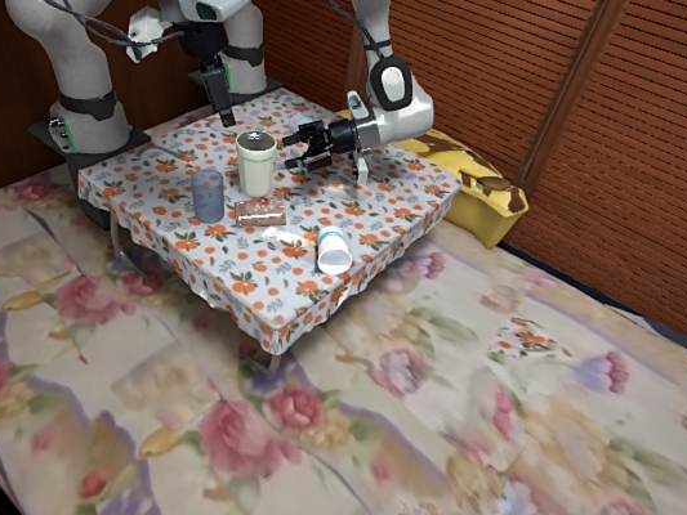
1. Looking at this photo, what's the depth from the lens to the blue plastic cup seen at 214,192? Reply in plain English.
Seen from the camera, the blue plastic cup seen at 214,192 lies at a depth of 987 millimeters.
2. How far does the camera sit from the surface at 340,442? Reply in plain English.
The distance from the camera to the surface at 340,442 is 1006 millimeters.
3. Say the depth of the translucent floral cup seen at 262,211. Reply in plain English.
The distance from the camera to the translucent floral cup seen at 262,211 is 1016 millimeters.
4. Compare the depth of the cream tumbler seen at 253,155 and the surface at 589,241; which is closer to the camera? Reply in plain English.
Comparing how far the cream tumbler seen at 253,155 and the surface at 589,241 are from the camera, the nearer is the cream tumbler seen at 253,155.
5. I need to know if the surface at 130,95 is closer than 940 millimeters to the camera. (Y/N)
N
